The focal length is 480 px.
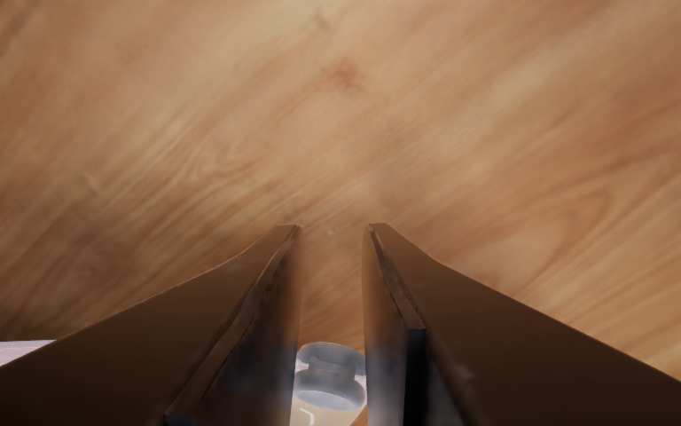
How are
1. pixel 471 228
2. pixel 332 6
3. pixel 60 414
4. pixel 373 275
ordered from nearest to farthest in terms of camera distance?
pixel 60 414 < pixel 373 275 < pixel 332 6 < pixel 471 228

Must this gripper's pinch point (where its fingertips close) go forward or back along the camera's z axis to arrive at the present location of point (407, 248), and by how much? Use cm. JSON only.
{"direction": "back", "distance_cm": 2.6}

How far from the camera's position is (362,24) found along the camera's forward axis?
0.391 feet

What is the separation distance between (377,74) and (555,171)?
0.06m

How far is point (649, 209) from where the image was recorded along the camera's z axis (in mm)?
143

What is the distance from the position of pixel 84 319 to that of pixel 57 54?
0.287 ft

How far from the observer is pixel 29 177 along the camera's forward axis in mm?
138

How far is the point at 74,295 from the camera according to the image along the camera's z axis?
15.7 cm

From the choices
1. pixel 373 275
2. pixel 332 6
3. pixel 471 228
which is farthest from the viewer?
pixel 471 228

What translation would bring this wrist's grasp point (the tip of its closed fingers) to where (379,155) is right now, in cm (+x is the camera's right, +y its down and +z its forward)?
(1.3, -3.3, 3.1)

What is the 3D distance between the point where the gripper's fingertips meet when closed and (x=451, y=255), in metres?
0.06

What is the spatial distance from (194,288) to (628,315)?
15.6 cm

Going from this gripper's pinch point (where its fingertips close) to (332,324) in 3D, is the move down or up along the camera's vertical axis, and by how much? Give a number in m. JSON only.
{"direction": "down", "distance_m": 0.022}

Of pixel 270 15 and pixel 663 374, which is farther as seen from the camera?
pixel 270 15

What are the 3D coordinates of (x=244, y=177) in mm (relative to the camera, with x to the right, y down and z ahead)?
(-28, -10, 138)

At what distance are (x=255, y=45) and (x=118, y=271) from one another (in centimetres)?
8.5

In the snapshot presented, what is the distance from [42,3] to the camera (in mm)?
117

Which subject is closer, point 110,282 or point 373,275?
point 373,275

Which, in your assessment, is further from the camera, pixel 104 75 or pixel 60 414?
pixel 104 75

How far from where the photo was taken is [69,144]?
0.438 feet

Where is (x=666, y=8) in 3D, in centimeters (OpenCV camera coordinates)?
(8.1, -5.1, 11.8)

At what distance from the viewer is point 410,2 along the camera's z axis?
117mm

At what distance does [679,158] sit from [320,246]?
10.7 cm

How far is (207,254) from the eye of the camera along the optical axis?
15.0 cm

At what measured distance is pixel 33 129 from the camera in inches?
5.18

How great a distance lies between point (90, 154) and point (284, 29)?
6.6cm

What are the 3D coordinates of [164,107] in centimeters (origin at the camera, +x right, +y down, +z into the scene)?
(-4.8, -2.8, 12.9)
